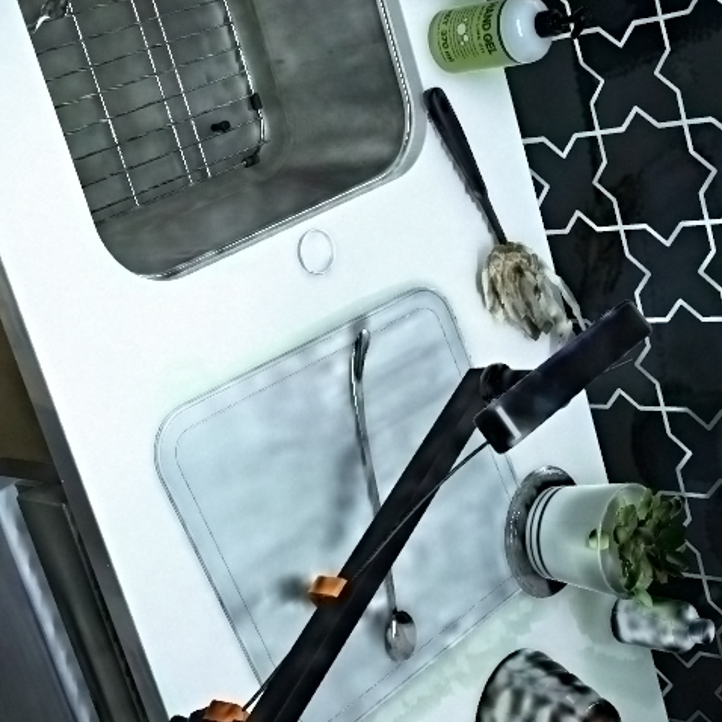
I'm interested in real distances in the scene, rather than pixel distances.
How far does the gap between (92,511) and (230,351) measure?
7.54 inches

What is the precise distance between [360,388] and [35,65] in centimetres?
43.3

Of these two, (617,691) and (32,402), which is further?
(617,691)

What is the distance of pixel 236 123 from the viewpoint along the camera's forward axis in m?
1.55

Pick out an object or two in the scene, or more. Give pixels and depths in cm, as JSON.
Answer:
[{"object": "sink bottom grid", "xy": [248, 162], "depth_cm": 153.0}, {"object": "dish mop", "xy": [520, 275], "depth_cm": 147.7}, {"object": "potted plant", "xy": [627, 521], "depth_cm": 143.8}]

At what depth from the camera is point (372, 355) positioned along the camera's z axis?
136.4 centimetres

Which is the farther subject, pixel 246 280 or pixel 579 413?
pixel 579 413

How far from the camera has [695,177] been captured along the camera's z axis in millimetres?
1383

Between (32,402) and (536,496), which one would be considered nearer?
(32,402)

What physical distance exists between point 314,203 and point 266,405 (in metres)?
0.21

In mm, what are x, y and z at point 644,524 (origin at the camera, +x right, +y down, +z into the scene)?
(302, 175, 1469)

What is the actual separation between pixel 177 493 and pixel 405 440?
0.28 meters

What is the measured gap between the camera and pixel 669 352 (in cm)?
149.6

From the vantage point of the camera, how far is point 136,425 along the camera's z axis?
1182 millimetres

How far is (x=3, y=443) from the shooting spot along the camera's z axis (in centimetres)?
125.9

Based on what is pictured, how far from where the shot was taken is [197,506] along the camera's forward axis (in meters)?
1.22

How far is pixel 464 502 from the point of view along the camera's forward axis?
4.789ft

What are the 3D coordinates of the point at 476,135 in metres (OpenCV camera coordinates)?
(0.123, -0.242, 1.469)
